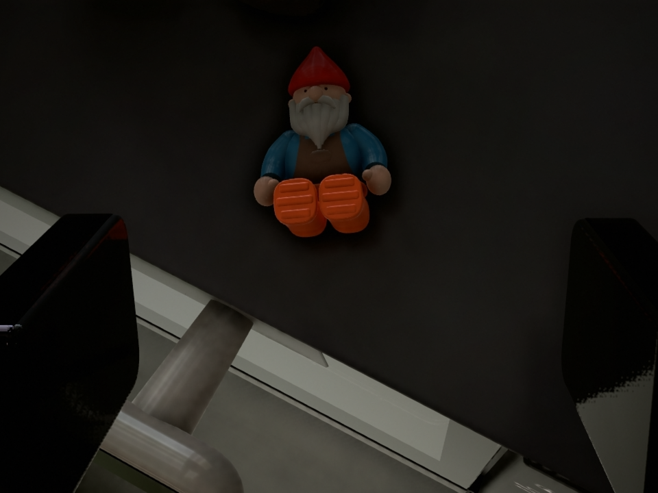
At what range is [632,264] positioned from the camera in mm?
90

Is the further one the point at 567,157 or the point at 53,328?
the point at 567,157

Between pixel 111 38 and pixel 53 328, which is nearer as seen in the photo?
pixel 53 328

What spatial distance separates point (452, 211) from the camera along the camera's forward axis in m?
0.173

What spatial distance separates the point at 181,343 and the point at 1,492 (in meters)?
0.111

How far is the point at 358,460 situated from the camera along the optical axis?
370 mm

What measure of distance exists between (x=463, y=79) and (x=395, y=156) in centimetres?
2.0

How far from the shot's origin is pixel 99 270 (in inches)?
3.93

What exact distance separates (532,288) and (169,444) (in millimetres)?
72

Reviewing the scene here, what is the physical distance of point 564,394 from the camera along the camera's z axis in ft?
0.539

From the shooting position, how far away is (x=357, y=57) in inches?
7.17

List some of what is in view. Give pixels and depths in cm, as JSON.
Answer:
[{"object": "small toy", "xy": [314, 192], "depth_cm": 16.3}]

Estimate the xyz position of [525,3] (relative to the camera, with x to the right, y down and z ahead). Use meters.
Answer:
(0.038, -0.047, 0.178)

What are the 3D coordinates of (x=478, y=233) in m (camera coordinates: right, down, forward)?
(0.028, -0.002, 0.172)

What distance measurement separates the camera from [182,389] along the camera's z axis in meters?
0.181

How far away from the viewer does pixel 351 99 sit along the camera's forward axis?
0.175 metres

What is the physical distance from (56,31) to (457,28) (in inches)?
3.26

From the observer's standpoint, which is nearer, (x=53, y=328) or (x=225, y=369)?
(x=53, y=328)
